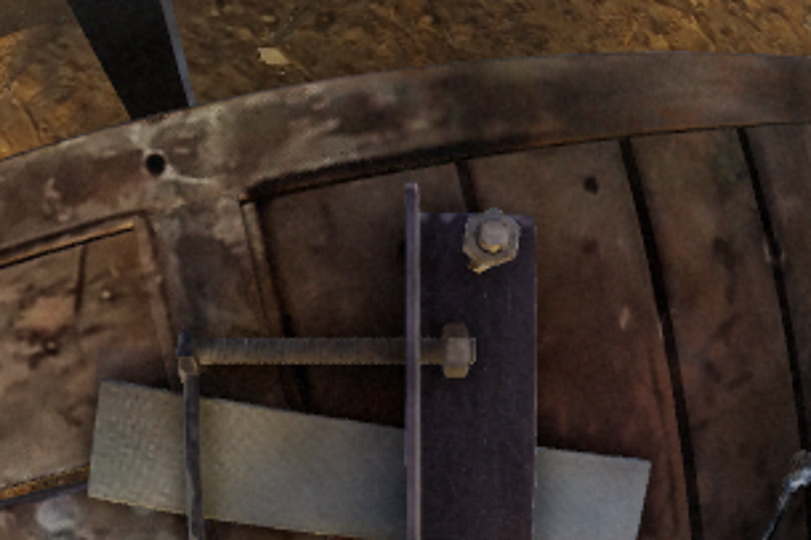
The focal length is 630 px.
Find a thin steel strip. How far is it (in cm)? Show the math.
Location: (365, 488)
Edge pixels: (294, 528), (310, 415)
Apparent span = √((310 − 294)² + (528 − 415)²) = 114 px
Actual span ≈ 3.6 cm
Depth = focal length × actual span / apparent span = 630 × 3.6 / 114 = 19.9 cm
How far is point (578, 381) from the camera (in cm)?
21.7
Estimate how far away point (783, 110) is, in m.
0.24
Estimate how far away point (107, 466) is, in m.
0.17
